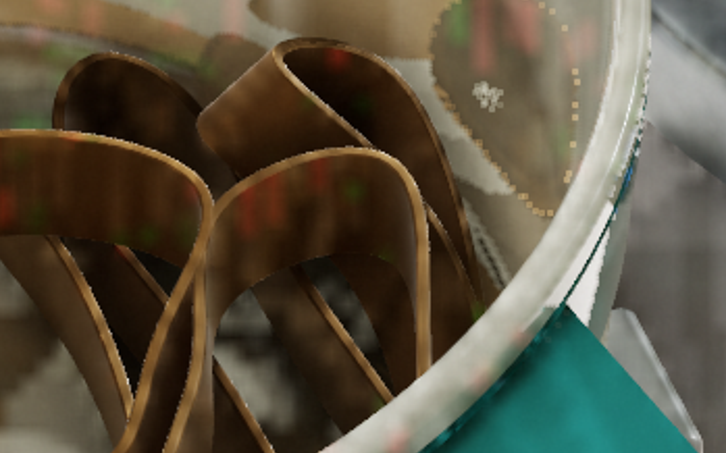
depth of the rubber band at (x=325, y=219) - 0.344 m
estimated depth of point (x=192, y=34) - 0.374 m
depth to point (x=510, y=429) - 0.277 m
depth at point (x=519, y=321) - 0.278 m
depth to point (x=148, y=296) - 0.345 m
estimated depth of point (x=562, y=13) - 0.324 m
distance from camera to point (x=435, y=310) - 0.348 m
point (x=296, y=158) camera depth - 0.338 m
